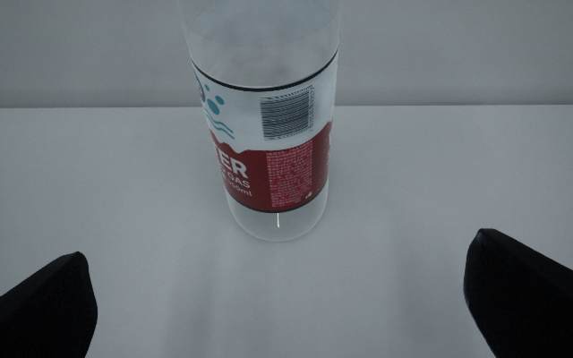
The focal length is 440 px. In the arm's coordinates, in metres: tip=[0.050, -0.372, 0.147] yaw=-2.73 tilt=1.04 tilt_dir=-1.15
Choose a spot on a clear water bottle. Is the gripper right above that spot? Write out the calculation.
Clear water bottle: pixel (286, 43)
Spot straight below the gripper: below the picture
Gap right in the picture ≈ 0.004 m
Gap up in the picture ≈ 0.075 m
Picture right, in the arm's axes = (cos(yaw), sin(yaw)) = (cos(-2.73), sin(-2.73)) = (-0.916, -0.400)
Picture up, in the arm's axes = (-sin(yaw), cos(yaw)) = (0.400, -0.916)
Move = gap right × picture right + gap up × picture up = 0.004 × (-0.916, -0.400) + 0.075 × (0.400, -0.916) = (0.026, -0.070) m
New position = tip + move = (0.050, -0.372) + (0.026, -0.070) = (0.076, -0.442) m
Distance to move = √(0.026² + (-0.070)²) = 0.075 m
Lined up (within 0.02 m)? 0.075 ≥ 0.02, so no
